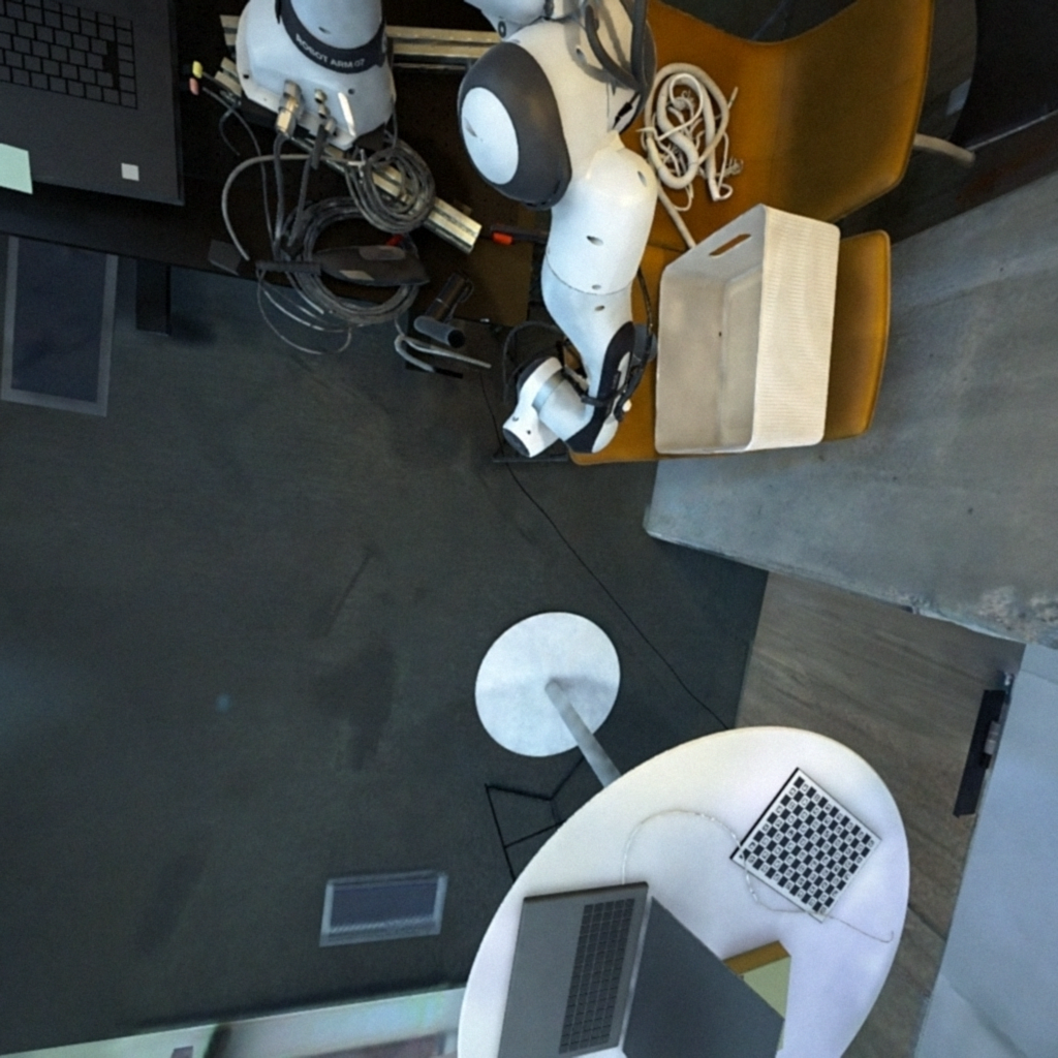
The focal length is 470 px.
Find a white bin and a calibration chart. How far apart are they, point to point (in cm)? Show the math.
White bin: pixel (781, 285), depth ≈ 74.2 cm
Calibration chart: pixel (808, 832), depth ≈ 87.0 cm
Offset across the image ≈ 95.8 cm
Depth offset = 87.0 - 74.2 = 12.8 cm
Distance = √(offset across the image² + depth offset²) = √(95.8² + 12.8²) = 96.7 cm
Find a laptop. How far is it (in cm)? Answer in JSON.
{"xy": [563, 1016], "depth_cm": 76.5}
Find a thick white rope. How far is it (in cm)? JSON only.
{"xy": [689, 177], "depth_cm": 96.2}
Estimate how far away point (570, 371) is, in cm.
76.8
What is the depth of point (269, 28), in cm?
62.5
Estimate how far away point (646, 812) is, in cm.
76.7
